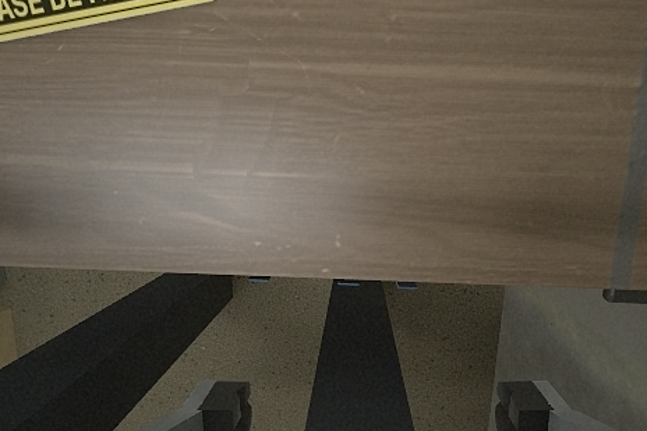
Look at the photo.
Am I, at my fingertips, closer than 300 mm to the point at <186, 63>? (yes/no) No
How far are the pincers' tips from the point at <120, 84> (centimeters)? Around 41.7 cm
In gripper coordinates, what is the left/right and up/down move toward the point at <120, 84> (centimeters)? Left by 24.5 cm, then up by 14.5 cm
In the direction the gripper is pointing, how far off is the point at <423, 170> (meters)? Around 0.308 m
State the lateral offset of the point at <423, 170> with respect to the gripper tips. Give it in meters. Right by 0.061 m
